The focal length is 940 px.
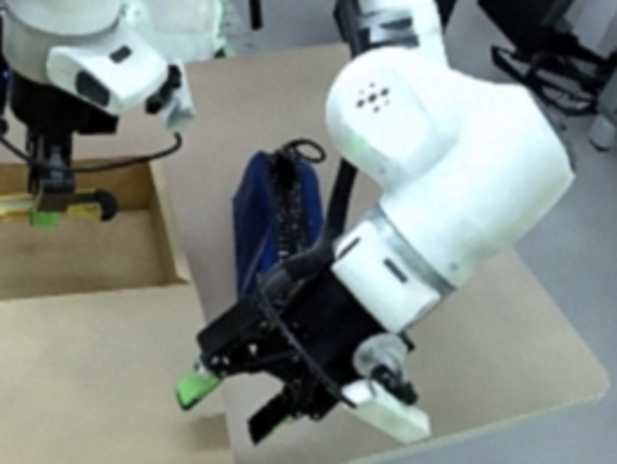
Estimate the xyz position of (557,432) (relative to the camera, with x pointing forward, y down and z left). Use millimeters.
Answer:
(2076, 426, -517)

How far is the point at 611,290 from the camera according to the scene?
7.930ft

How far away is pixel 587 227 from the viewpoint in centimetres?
256.2

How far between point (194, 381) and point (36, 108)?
25.2cm

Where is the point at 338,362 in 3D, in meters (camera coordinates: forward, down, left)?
(0.704, 0.097, -0.021)

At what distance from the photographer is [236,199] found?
3.453ft

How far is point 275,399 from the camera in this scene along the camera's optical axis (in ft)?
2.633

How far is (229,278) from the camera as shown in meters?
0.994

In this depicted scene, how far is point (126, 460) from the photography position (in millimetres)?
750

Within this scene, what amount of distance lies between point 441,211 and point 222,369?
0.660ft

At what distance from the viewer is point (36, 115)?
73.2 centimetres

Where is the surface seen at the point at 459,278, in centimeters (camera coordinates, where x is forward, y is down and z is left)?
(71.1, 3.5, -10.8)

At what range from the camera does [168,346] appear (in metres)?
0.811

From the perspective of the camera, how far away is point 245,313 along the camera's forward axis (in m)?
0.706
